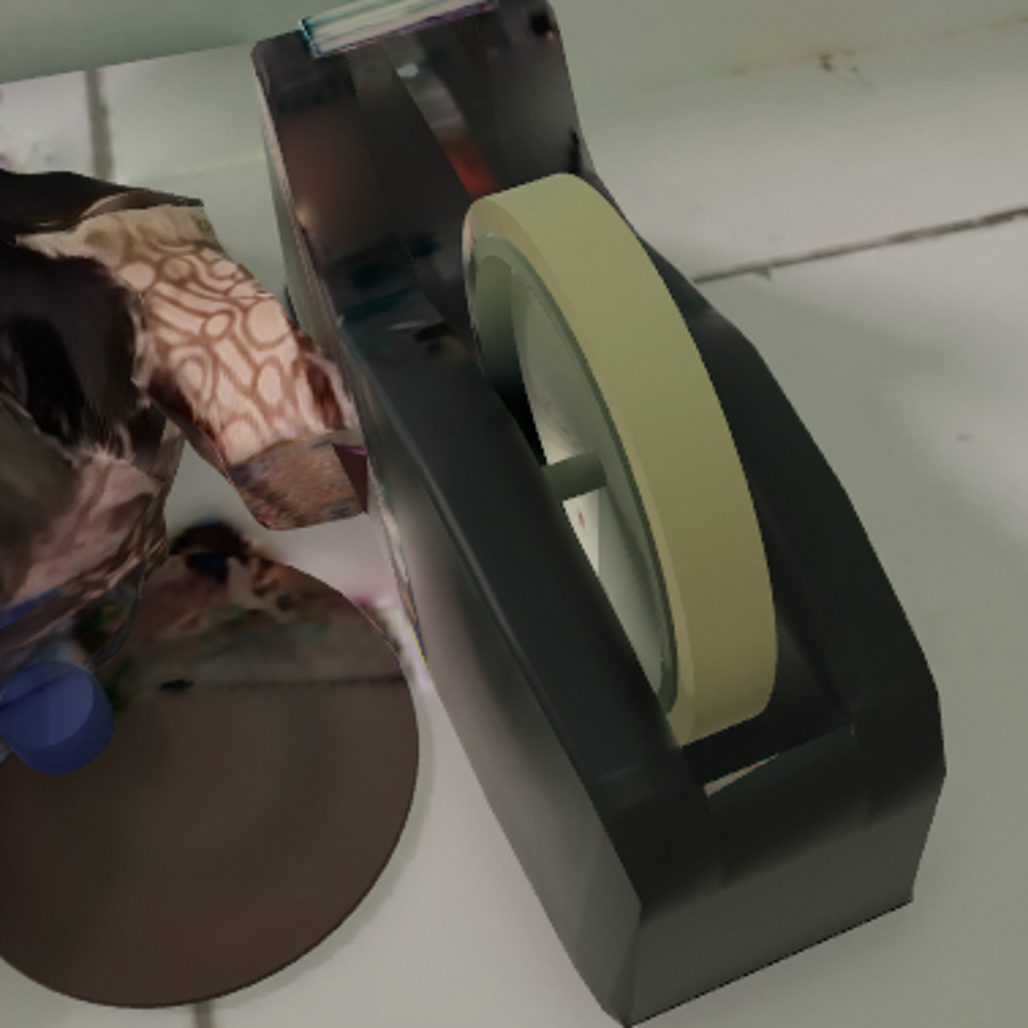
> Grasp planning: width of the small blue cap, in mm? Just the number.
18
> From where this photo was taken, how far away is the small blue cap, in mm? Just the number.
245
